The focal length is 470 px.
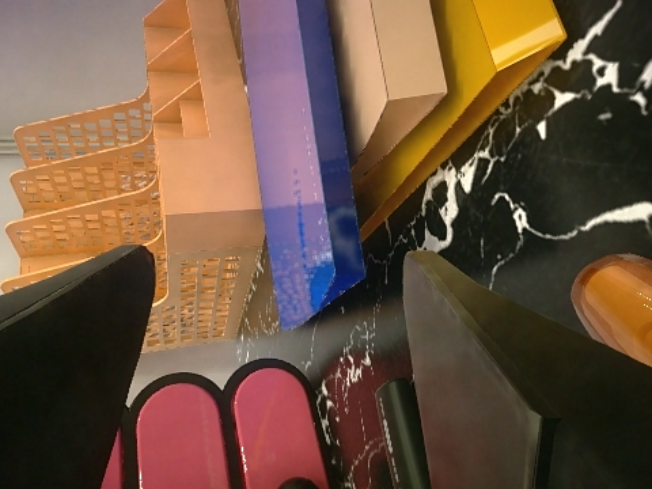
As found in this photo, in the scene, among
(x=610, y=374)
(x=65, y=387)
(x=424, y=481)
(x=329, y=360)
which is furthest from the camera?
(x=329, y=360)

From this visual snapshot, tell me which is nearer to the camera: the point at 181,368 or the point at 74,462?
the point at 74,462

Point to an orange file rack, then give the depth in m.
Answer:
(203,173), 0.405 m

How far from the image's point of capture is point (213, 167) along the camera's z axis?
411mm

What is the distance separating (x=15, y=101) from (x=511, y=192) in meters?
0.91

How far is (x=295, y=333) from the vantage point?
0.37 metres

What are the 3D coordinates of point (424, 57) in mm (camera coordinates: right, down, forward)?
(28, -54, 135)

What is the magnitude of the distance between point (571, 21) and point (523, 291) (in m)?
0.07

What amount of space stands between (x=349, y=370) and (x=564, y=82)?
0.19 metres

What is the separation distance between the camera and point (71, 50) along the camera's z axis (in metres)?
0.76

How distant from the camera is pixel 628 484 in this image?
0.119 ft

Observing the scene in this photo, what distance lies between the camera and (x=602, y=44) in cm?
10.7

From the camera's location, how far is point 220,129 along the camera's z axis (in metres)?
0.44

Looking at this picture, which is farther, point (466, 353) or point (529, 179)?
point (529, 179)

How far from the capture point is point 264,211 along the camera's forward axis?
0.39 meters

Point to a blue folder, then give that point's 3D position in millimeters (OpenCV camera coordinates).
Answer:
(273, 98), at (-34, -95, 305)

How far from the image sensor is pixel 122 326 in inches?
3.61

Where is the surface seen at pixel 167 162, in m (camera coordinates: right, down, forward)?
(-0.136, -0.071, 0.401)

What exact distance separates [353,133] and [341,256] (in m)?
0.06
